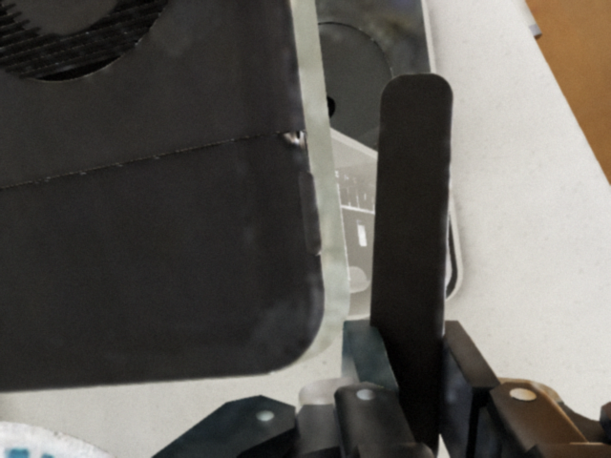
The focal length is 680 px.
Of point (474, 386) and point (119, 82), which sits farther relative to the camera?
point (119, 82)

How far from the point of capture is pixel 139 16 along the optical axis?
0.257m

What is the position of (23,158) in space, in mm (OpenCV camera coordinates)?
(-111, -28, 269)

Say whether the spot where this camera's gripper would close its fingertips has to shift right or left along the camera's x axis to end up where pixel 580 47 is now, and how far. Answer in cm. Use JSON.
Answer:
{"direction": "right", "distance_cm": 53.1}

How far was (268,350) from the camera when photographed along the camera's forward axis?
231 millimetres

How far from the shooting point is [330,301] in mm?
237

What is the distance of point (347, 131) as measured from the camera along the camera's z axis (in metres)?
0.545

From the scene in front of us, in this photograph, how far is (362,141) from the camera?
54.0 cm

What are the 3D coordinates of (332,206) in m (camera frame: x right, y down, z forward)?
(0.010, -0.008, 0.253)

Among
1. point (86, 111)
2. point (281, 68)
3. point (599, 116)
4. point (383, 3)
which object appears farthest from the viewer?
point (599, 116)

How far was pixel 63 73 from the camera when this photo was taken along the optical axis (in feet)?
0.881

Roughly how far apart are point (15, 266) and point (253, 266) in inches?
4.06

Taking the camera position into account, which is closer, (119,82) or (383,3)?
(119,82)

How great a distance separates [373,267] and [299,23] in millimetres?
122

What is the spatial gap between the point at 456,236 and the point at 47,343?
1.131ft

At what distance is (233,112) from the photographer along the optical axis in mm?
237

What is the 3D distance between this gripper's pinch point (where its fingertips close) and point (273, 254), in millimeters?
75

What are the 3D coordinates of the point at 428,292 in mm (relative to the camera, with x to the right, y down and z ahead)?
(28, 14, 154)

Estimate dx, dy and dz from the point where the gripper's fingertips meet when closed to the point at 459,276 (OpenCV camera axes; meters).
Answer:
(0.094, 0.004, 0.350)

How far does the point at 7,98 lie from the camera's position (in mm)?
273

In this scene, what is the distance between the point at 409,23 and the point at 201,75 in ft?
1.067

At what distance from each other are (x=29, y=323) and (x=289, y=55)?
0.144 metres

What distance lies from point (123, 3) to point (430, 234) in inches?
6.40

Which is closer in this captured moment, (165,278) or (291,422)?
(291,422)

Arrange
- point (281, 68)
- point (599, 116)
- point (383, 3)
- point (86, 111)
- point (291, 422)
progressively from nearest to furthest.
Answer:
1. point (291, 422)
2. point (281, 68)
3. point (86, 111)
4. point (383, 3)
5. point (599, 116)

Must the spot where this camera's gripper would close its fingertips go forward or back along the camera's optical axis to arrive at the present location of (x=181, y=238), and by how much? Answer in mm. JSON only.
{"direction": "forward", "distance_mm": 75}

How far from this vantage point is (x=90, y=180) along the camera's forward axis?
0.844 ft
